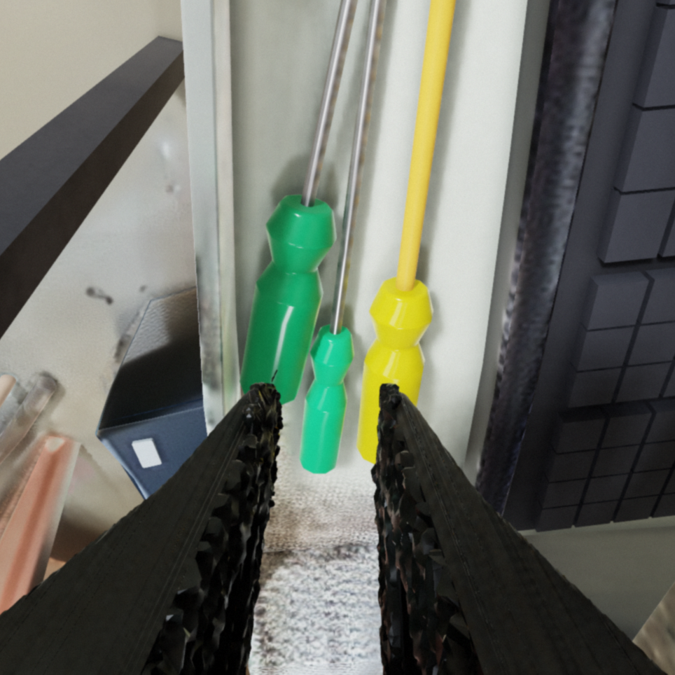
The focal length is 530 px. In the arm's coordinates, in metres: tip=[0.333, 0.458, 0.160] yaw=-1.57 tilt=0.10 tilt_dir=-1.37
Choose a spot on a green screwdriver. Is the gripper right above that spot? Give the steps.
Green screwdriver: at (290, 245)
Where the gripper would land: (311, 238)
Offset right in the picture ≈ -0.006 m
Offset up in the picture ≈ -0.001 m
Picture right, in the arm's axes = (cos(yaw), sin(yaw)) = (cos(-1.57), sin(-1.57)) = (0.001, -1.000)
Picture up, in the arm's axes = (-sin(yaw), cos(yaw)) = (1.000, 0.001)
Move = offset right × picture right + offset up × picture up = -0.006 × (0.001, -1.000) + (-0.001) × (1.000, 0.001) = (-0.001, 0.006) m
Goal = tip + move = (0.333, 0.458) + (-0.001, 0.006) = (0.332, 0.464) m
Length of the move = √((-0.001)² + 0.006²) = 0.006 m
Lined up (within 0.02 m)? 0.006 < 0.02, so yes
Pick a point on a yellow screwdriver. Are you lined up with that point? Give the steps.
Yellow screwdriver: at (407, 313)
Where the gripper would land: (311, 238)
Offset right in the picture ≈ 0.032 m
Offset up in the picture ≈ -0.027 m
Picture right, in the arm's axes = (cos(yaw), sin(yaw)) = (cos(-1.57), sin(-1.57)) = (0.001, -1.000)
Picture up, in the arm's axes = (-sin(yaw), cos(yaw)) = (1.000, 0.001)
Move = offset right × picture right + offset up × picture up = 0.032 × (0.001, -1.000) + (-0.027) × (1.000, 0.001) = (-0.027, -0.032) m
Goal = tip + move = (0.333, 0.458) + (-0.027, -0.032) = (0.306, 0.426) m
Length of the move = √((-0.027)² + (-0.032)²) = 0.042 m
Lined up (within 0.02 m)? 0.042 ≥ 0.02, so no
